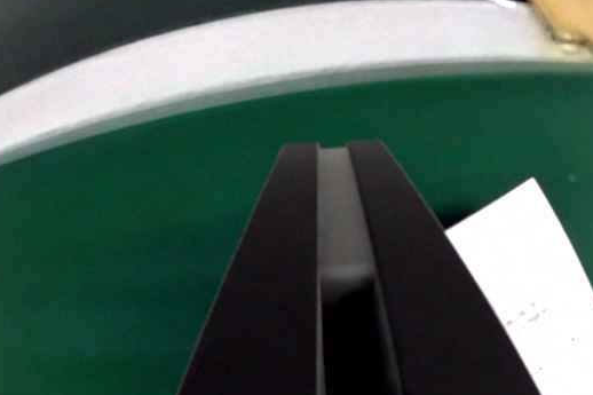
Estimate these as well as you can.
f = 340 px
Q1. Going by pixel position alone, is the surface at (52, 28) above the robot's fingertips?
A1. yes

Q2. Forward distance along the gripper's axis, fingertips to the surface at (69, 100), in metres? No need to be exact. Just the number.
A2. 0.11

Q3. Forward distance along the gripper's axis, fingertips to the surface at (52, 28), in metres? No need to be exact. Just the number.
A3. 0.18

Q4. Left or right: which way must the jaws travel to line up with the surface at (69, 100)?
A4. left

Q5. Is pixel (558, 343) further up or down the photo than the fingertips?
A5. down

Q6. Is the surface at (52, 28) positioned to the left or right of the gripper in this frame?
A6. left

